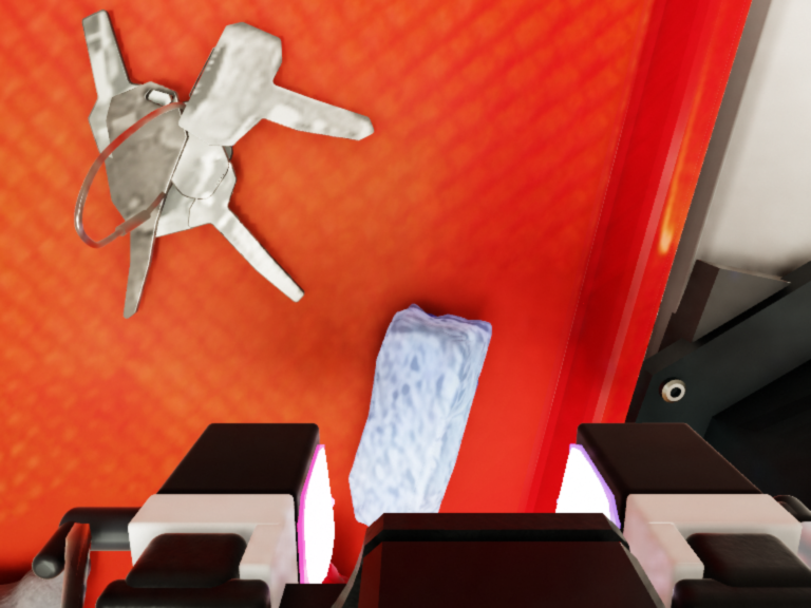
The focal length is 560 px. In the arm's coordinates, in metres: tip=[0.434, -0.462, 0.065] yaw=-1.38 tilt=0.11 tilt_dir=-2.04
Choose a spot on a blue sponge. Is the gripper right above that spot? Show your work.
Blue sponge: at (403, 418)
Spot straight below the gripper: (427, 413)
Gap right in the image ~ -0.007 m
Gap up in the image ~ -0.004 m
Image right, in the arm's axes = (cos(yaw), sin(yaw)) = (cos(-1.38), sin(-1.38)) = (0.190, -0.982)
Image up, in the arm's axes = (-sin(yaw), cos(yaw)) = (0.982, 0.190)
Move = gap right * image right + gap up * image up = -0.007 * (0.190, -0.982) + (-0.004) * (0.982, 0.190) = (-0.005, 0.006) m
New position = tip + move = (0.434, -0.462) + (-0.005, 0.006) = (0.429, -0.456) m
Length of the move = sqrt((-0.005)**2 + 0.006**2) = 0.008 m
Lined up (within 0.02 m)? 0.008 < 0.02, so yes
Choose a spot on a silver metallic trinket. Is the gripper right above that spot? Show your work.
Silver metallic trinket: at (196, 185)
Spot straight below the gripper: (427, 413)
Gap right in the image ~ -0.064 m
Gap up in the image ~ 0.064 m
Image right, in the arm's axes = (cos(yaw), sin(yaw)) = (cos(-1.38), sin(-1.38)) = (0.190, -0.982)
Image up, in the arm's axes = (-sin(yaw), cos(yaw)) = (0.982, 0.190)
Move = gap right * image right + gap up * image up = -0.064 * (0.190, -0.982) + 0.064 * (0.982, 0.190) = (0.051, 0.075) m
New position = tip + move = (0.434, -0.462) + (0.051, 0.075) = (0.485, -0.387) m
Length of the move = sqrt(0.051**2 + 0.075**2) = 0.091 m
Lined up (within 0.02 m)? 0.091 >= 0.02, so no
